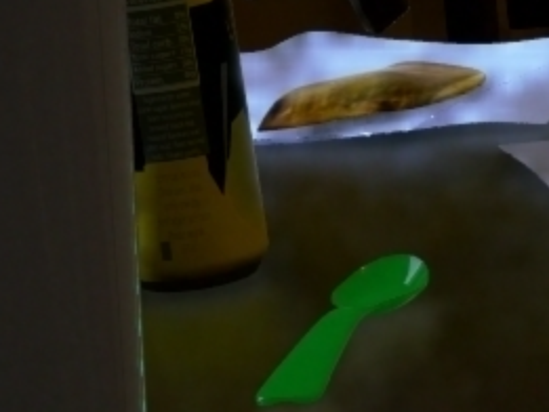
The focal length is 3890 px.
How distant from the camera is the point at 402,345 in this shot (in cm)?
134.7

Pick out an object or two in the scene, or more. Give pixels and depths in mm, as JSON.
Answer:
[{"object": "green spoon", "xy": [289, 381], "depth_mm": 1301}]

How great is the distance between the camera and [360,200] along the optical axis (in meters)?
1.59

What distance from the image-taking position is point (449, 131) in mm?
1710

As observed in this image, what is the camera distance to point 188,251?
1467 mm

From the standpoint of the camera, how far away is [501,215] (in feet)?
5.01

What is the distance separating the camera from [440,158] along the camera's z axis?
165.4 centimetres

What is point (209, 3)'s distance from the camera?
4.779 feet
